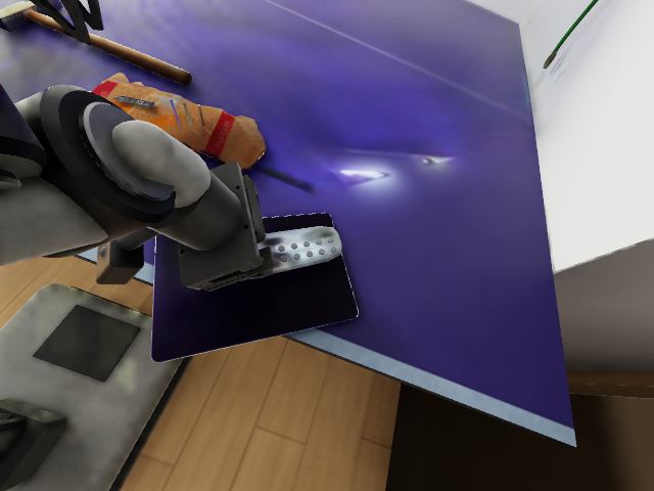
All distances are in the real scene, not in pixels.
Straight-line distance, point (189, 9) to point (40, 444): 42 inches.
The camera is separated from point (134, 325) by 29 inches.
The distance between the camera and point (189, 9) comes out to 23 inches.
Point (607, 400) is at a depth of 16 inches.
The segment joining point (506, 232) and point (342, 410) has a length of 33 inches.
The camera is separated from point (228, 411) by 34 inches.
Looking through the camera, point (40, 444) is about 22 inches away.
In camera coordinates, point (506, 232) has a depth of 19 inches.
